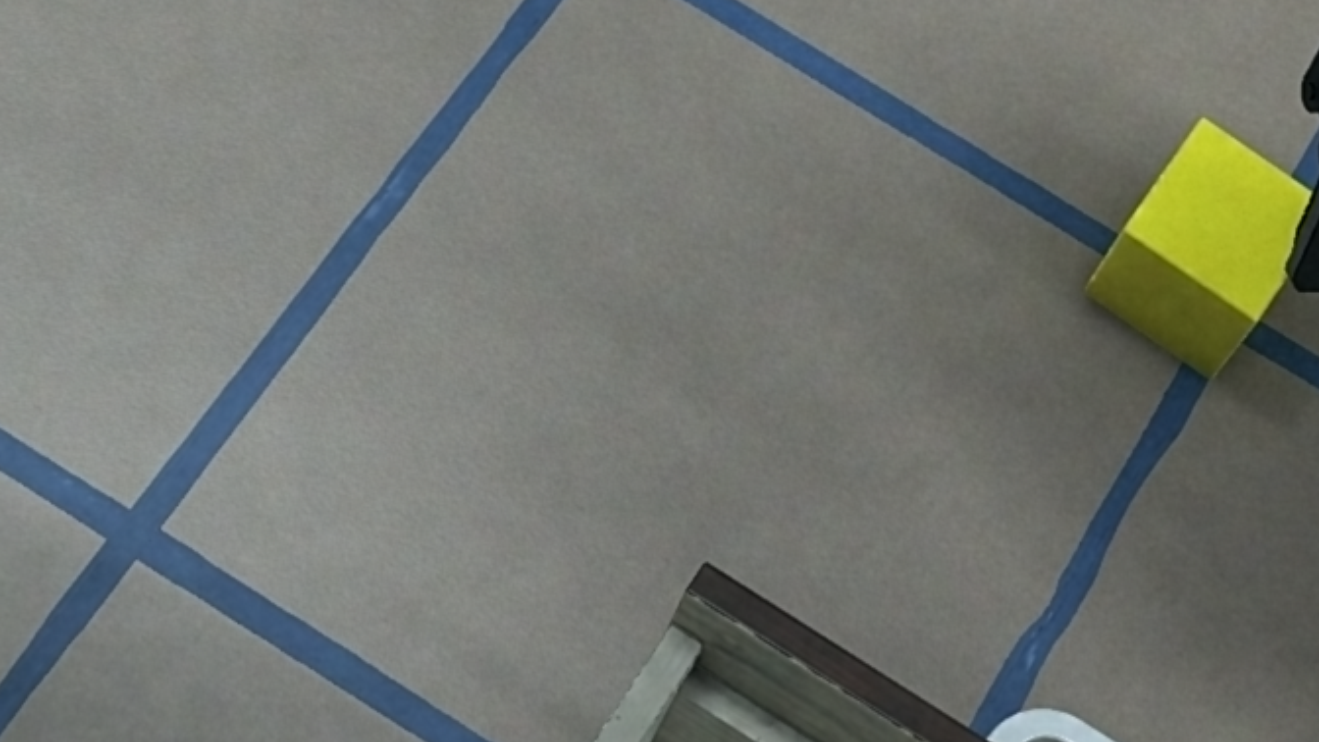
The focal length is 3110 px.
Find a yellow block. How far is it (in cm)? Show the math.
Pixel: (1223, 258)
Opposite edges: (1148, 335), (1268, 162)
Size in pixels = √((1268 - 1148)² + (335 - 162)²) = 211 px
True size ≈ 6.7 cm
Distance = focal length · true size / size in pixels = 3110 · 6.7 / 211 = 98.8 cm
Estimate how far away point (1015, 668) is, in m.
0.919
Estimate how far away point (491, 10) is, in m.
0.980
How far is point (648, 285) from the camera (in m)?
0.949
